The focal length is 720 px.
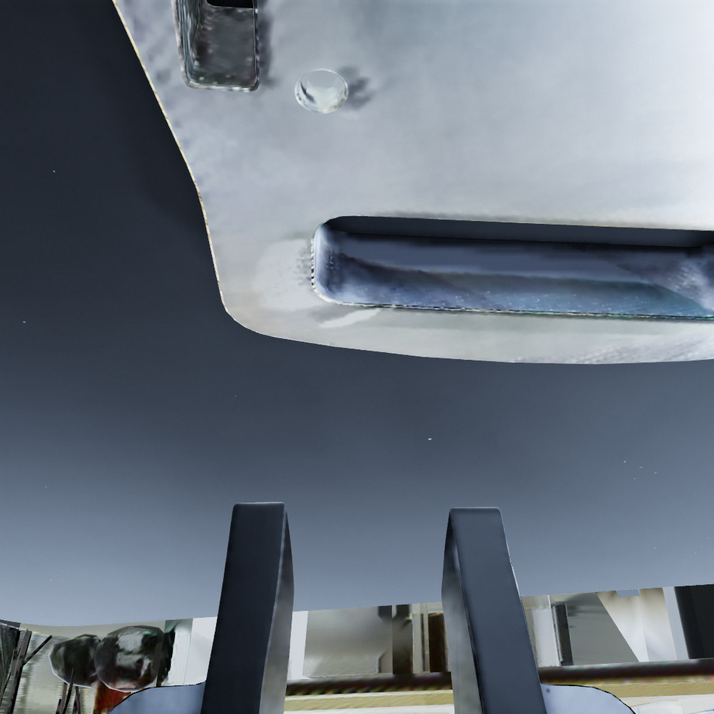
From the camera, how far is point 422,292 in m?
0.15

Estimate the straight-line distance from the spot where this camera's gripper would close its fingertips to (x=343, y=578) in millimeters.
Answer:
305

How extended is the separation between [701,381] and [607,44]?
14.2 cm

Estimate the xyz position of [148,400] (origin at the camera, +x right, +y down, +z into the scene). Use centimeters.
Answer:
(-6.6, 1.4, 22.8)

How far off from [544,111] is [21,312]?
14.4 cm

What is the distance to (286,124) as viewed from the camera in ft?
0.36

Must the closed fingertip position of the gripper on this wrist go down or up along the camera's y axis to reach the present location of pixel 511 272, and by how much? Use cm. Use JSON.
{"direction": "up", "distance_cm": 4.7}

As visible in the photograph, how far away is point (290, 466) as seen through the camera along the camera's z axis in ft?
0.89

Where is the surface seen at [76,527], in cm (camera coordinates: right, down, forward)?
(-13.0, 7.9, 33.6)

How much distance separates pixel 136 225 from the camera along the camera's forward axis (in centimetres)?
15.9

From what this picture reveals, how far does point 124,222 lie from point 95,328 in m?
0.05

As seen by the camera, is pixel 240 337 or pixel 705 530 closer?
pixel 240 337

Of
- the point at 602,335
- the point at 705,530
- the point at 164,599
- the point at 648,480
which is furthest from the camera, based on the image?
the point at 164,599

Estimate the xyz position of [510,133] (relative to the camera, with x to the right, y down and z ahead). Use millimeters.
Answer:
(23, -34, 110)

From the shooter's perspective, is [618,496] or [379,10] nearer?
[379,10]

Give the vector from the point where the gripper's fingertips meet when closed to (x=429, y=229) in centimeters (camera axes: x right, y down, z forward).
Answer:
(1.4, -5.7, 4.8)

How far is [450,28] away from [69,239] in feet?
0.34

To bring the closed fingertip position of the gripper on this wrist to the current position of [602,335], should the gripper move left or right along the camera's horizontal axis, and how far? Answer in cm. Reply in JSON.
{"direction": "right", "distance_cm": 5.2}

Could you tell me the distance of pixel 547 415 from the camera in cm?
23.2

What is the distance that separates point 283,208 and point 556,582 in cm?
33.7

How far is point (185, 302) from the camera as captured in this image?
18.3 cm

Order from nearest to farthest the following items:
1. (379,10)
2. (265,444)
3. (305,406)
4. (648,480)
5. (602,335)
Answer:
(379,10) → (602,335) → (305,406) → (265,444) → (648,480)

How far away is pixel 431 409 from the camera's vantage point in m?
0.23

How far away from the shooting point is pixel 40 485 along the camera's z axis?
0.958 ft

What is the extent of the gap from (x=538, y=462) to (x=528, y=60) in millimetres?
187

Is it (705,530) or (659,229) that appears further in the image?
(705,530)

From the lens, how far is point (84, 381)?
21.9cm
